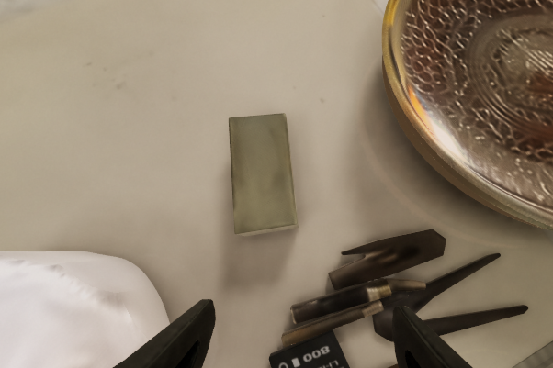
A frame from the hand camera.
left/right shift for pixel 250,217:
1.8 inches to the left
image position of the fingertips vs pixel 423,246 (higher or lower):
lower
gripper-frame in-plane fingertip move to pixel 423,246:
4.0 inches to the right, 1.1 inches down
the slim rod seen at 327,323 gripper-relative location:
0.7 inches to the right, 3.0 inches down, 1.9 inches forward
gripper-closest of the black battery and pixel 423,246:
the black battery
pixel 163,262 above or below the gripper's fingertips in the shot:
above
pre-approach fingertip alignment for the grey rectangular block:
1.3 inches to the left, 1.1 inches up
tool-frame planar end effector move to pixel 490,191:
5.1 inches to the right, 1.1 inches up
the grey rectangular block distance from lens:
7.0 inches
